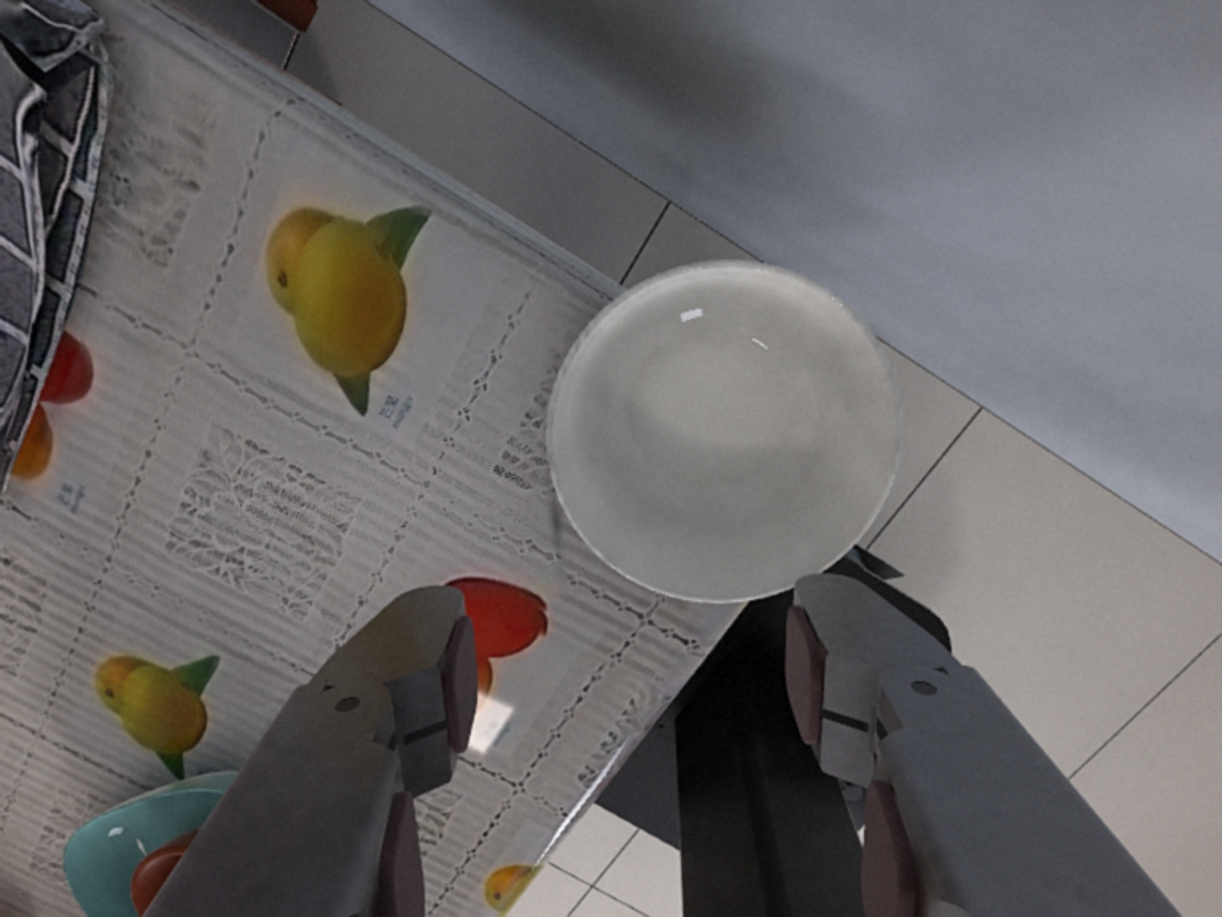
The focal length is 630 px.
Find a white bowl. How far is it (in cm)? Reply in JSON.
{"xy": [739, 427], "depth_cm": 28.0}
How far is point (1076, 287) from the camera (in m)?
0.320
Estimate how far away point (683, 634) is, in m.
0.318
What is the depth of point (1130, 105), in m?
0.176
